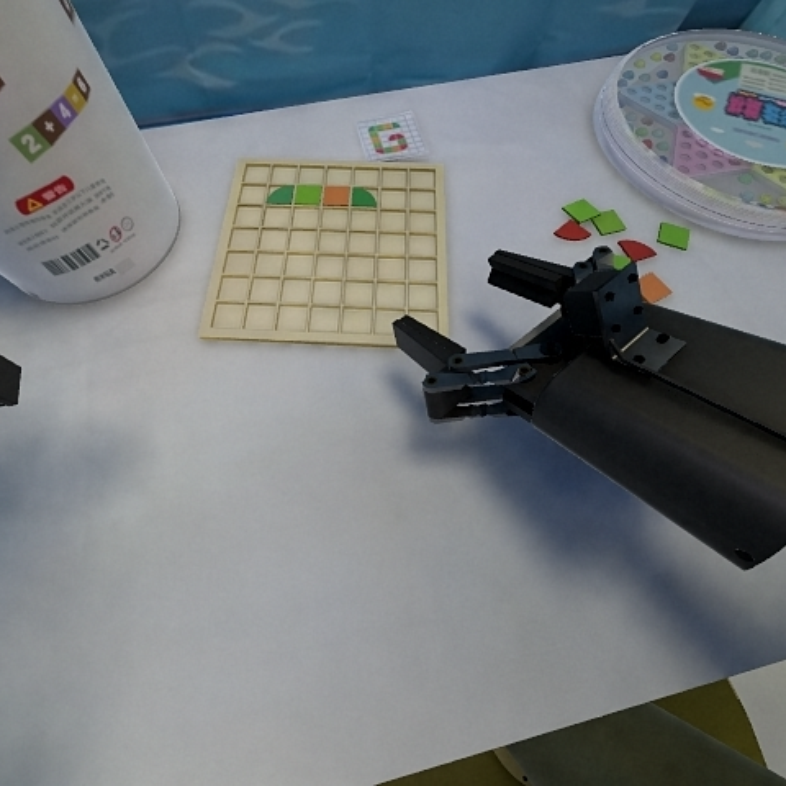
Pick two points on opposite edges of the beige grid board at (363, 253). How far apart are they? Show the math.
Real size ≈ 22.1 cm
Endpoints: (218, 249), (446, 256)
Size in pixels = √((446 - 218)² + (256 - 249)²) = 228 px
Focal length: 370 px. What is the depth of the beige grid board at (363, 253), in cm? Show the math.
Distance from the camera = focal length × real size / size in pixels = 370 × 22.1 / 228 = 35.9 cm
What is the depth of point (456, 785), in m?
0.513
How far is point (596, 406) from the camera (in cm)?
16.4
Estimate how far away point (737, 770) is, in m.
0.263
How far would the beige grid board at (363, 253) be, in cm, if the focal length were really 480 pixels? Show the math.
Distance from the camera = focal length × real size / size in pixels = 480 × 22.1 / 228 = 46.5 cm
